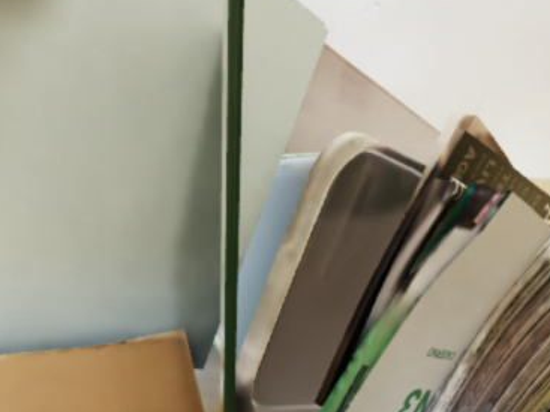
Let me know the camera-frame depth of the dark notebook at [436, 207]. 309 millimeters
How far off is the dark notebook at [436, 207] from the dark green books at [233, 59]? 243 millimeters
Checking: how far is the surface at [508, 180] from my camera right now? 397 millimeters
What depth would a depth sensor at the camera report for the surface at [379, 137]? 512 millimeters
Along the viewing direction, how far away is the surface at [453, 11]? 743 millimeters
